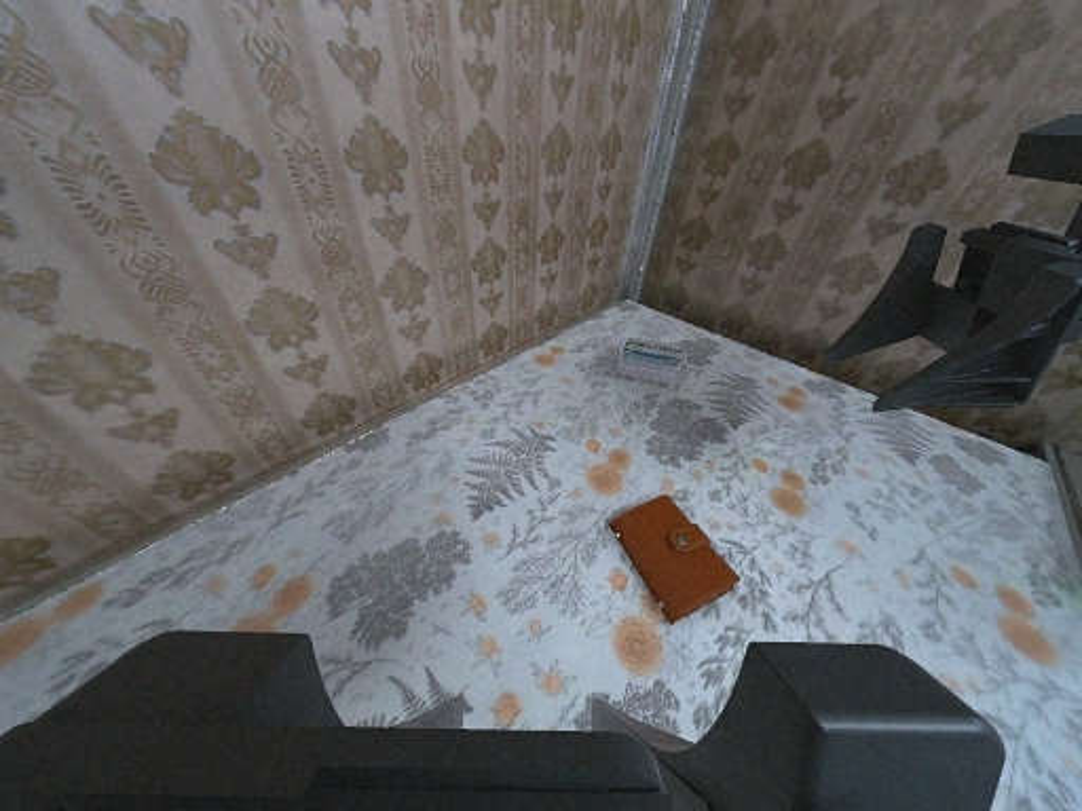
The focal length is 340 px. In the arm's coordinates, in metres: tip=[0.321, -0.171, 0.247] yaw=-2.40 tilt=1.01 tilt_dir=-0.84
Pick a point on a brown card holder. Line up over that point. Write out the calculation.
Brown card holder: pixel (647, 535)
Where the gripper would land: (520, 751)
Offset right in the image ≈ 0.120 m
Offset up in the image ≈ 0.155 m
Image right, in the arm's axes = (cos(yaw), sin(yaw)) = (cos(-2.40), sin(-2.40)) = (-0.737, -0.675)
Image up, in the arm's axes = (-sin(yaw), cos(yaw)) = (0.675, -0.737)
Move = offset right * image right + offset up * image up = 0.120 * (-0.737, -0.675) + 0.155 * (0.675, -0.737) = (0.016, -0.195) m
Target = tip + move = (0.321, -0.171) + (0.016, -0.195) = (0.337, -0.366) m
Distance to move = sqrt(0.016^2 + (-0.195)^2) = 0.196 m
Lined up already (within 0.02 m)? 0.196 >= 0.02, so no
